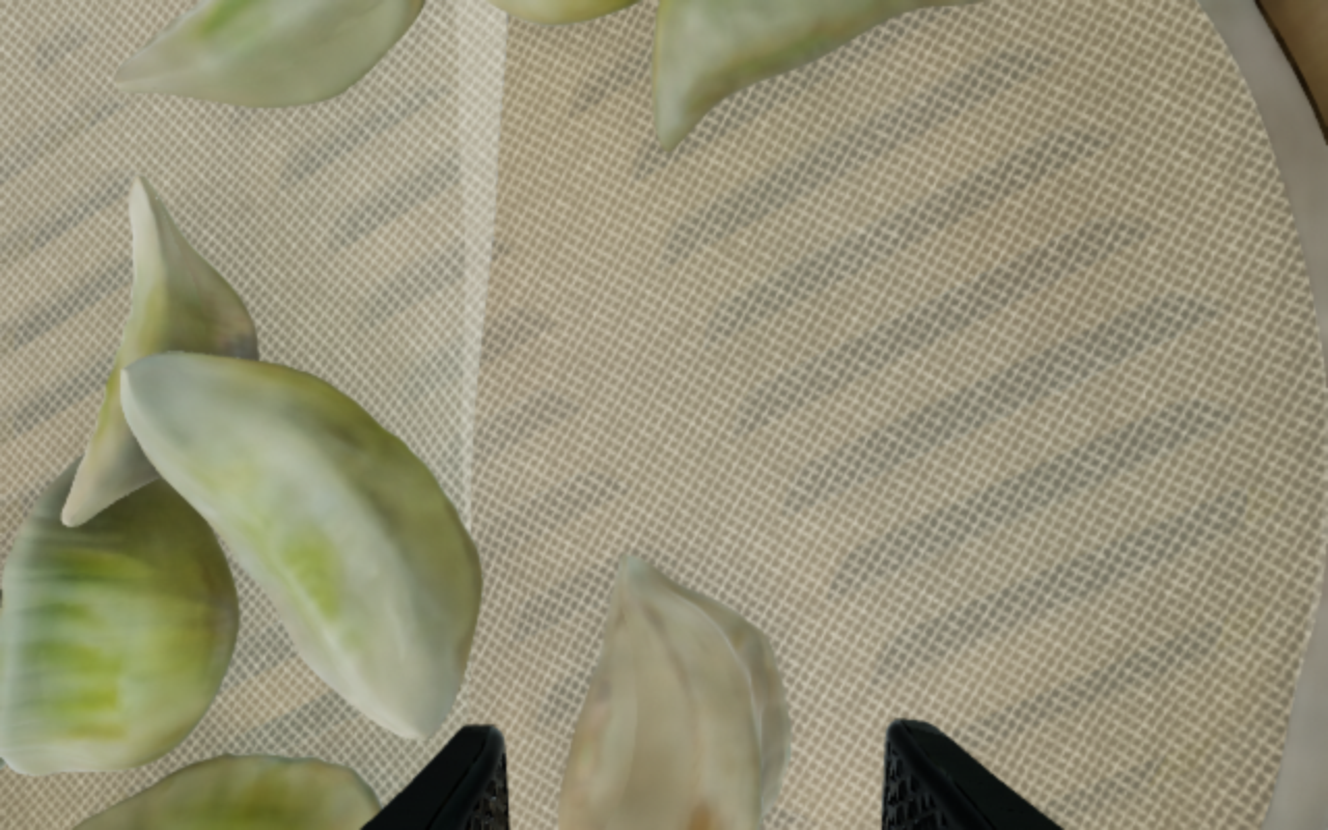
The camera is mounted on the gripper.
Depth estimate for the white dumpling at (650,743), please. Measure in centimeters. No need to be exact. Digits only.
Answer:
11
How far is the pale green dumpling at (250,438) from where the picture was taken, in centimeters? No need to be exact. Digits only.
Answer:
11
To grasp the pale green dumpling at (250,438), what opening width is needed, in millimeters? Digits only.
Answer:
31
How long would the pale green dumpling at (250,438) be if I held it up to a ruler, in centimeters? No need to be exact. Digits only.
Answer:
6
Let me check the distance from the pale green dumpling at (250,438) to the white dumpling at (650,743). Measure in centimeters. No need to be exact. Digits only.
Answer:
7
